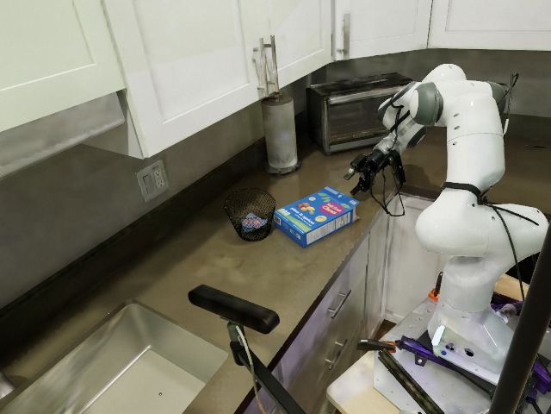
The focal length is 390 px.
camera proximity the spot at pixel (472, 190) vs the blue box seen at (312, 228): spot at pixel (472, 190)
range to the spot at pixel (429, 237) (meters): 0.8
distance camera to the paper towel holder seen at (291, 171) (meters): 1.7
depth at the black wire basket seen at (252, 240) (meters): 1.3
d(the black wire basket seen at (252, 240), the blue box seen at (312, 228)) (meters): 0.2
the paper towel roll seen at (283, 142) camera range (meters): 1.6
